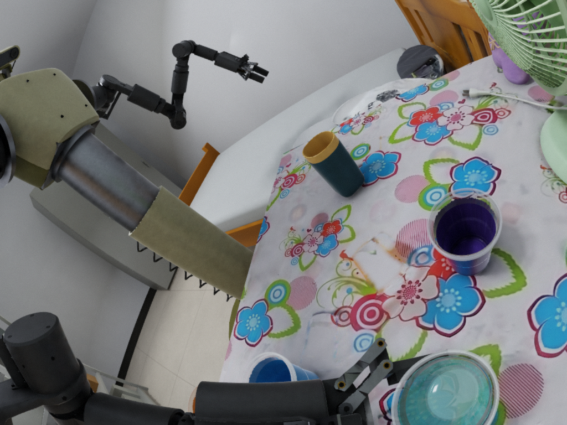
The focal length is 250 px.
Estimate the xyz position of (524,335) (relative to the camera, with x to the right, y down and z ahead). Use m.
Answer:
(0.235, 0.120, 0.138)

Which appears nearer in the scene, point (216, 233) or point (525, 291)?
point (525, 291)

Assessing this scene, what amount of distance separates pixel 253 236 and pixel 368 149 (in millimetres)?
930

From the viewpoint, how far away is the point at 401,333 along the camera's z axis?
23.8 centimetres

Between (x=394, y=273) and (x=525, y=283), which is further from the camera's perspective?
(x=394, y=273)

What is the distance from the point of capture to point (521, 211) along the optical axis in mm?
202

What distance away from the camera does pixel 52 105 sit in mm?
329

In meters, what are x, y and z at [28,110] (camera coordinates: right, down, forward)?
(-0.500, -0.199, 0.270)

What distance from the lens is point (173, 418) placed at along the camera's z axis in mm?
130

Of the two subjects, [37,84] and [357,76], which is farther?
[357,76]

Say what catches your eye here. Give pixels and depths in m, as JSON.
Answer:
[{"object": "purple plastic cup", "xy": [458, 215], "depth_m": 0.228}, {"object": "light green desk fan", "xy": [494, 29], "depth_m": 0.137}, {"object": "dark teal cup", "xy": [341, 164], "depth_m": 0.387}]

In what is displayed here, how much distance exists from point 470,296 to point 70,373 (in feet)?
1.273

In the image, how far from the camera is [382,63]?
3.742 ft

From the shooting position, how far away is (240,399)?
13.8 centimetres

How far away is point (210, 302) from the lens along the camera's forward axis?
186.3 centimetres

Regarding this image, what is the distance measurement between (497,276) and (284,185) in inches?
19.59

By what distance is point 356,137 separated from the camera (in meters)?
0.529

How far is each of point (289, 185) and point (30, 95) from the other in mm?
648
